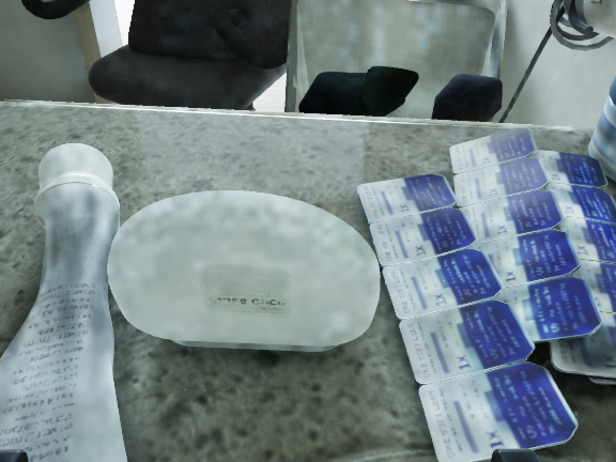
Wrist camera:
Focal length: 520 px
In this image, is point (558, 174) over 10 cm away from the camera?
A) No B) Yes
B) Yes

i need the depth for the blue white packets at (506, 405)
A) 17.5 cm B) 30.0 cm C) 51.6 cm D) 10.2 cm
A) 17.5 cm

Relative to the camera, is point (120, 188) farther off than point (307, 244)?
A) No B) Yes
B) Yes

Which has the larger distance to the camera, point (560, 344) or the white oval case at (208, 291)?
A) the white oval case at (208, 291) B) point (560, 344)
B) point (560, 344)

From the camera's point of view, which is nearer: point (419, 116) or point (483, 437)?
A) point (419, 116) B) point (483, 437)
B) point (483, 437)

depth of point (609, 437)
A) 159.0 cm B) 36.9 cm C) 17.8 cm D) 76.6 cm
C) 17.8 cm

